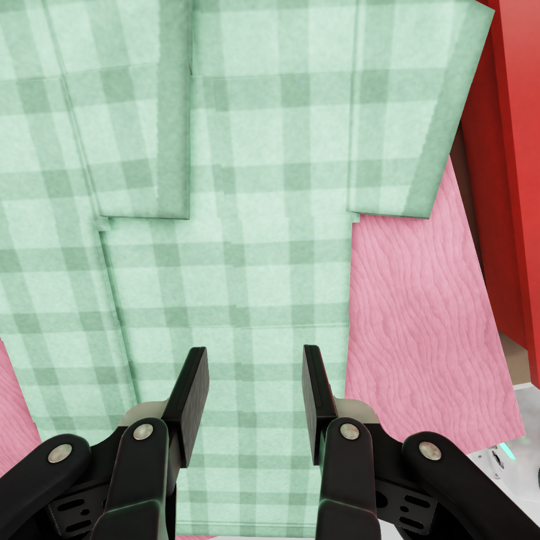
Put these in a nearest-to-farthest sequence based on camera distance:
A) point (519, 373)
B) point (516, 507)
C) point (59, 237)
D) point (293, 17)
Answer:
point (516, 507) → point (293, 17) → point (59, 237) → point (519, 373)

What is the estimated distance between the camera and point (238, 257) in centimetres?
17.1

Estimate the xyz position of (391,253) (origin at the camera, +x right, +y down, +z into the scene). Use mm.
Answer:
(72, -10, 175)

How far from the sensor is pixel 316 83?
143 millimetres

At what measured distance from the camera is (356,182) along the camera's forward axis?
0.515 feet

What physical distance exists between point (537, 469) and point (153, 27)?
55.1 centimetres

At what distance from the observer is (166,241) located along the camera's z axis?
16.8 centimetres

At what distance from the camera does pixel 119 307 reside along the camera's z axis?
181 millimetres

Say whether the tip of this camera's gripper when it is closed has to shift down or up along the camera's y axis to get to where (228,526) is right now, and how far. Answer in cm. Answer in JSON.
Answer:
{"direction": "down", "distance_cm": 17.5}

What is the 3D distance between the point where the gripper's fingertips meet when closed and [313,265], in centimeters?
7.0

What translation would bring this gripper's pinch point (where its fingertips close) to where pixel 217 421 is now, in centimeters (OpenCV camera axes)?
(-3.1, 6.9, 8.4)

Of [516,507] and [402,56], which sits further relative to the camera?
[402,56]

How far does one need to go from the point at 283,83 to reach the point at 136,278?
133 mm

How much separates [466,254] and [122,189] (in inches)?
7.84

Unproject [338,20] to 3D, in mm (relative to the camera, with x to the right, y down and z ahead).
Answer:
(31, -114, 134)

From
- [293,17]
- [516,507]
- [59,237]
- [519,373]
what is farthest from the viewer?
[519,373]

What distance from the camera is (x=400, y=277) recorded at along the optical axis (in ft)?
0.589

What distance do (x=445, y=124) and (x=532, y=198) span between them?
0.093 metres

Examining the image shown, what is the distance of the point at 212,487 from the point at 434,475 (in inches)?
8.74

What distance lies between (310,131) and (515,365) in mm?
337

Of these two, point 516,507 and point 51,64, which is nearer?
point 516,507

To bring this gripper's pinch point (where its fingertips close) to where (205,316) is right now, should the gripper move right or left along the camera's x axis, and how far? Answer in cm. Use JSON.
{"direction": "left", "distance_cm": 3.4}

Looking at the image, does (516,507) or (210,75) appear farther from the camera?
(210,75)

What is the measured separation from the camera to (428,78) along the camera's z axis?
142 mm

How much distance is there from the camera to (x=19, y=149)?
0.148 metres

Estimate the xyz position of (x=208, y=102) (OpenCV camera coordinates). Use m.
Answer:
(-0.031, -0.083, 0.145)

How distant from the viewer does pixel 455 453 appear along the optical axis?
72 mm
